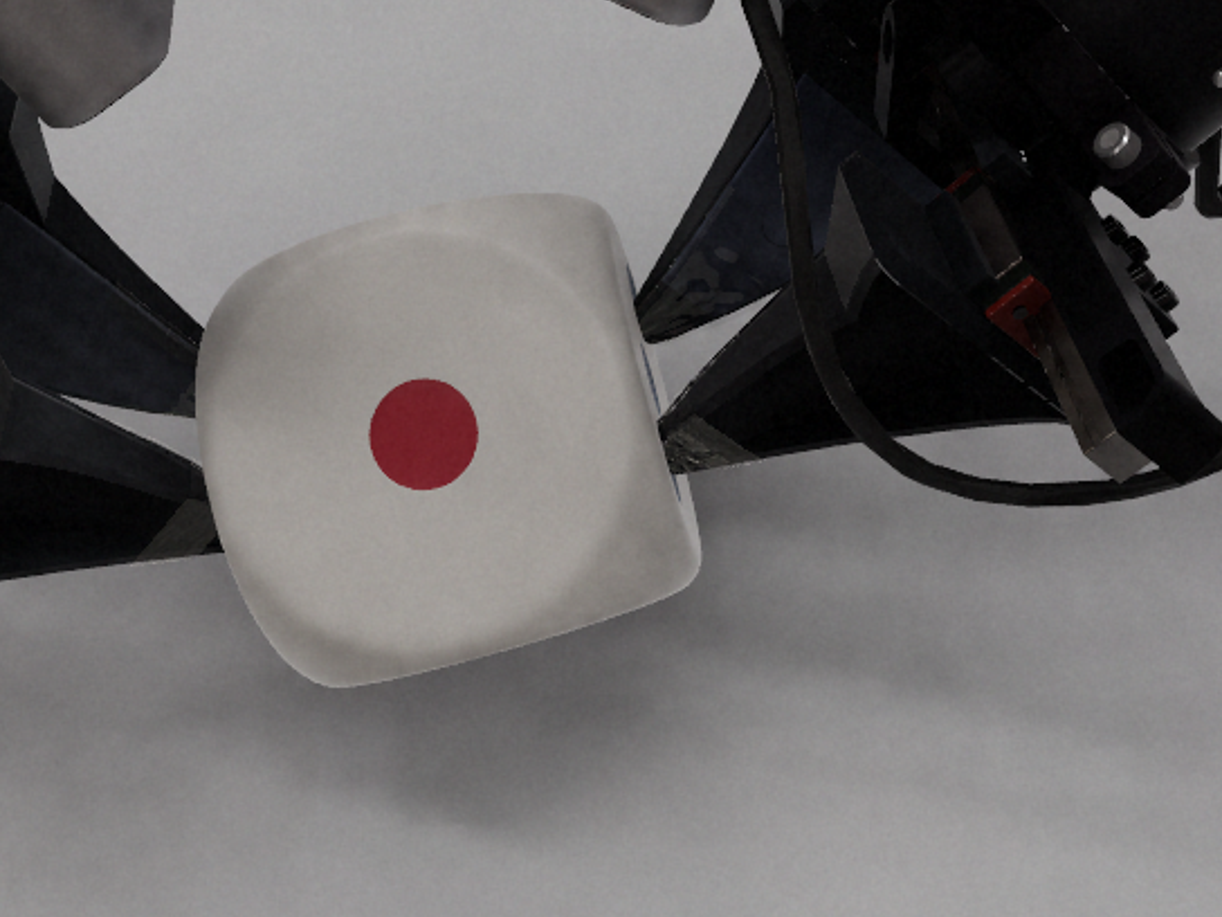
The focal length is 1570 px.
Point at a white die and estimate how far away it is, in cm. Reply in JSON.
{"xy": [486, 455], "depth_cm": 28.2}
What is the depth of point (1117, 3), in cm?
25.1
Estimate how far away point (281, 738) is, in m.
0.355
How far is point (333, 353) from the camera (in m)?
0.285
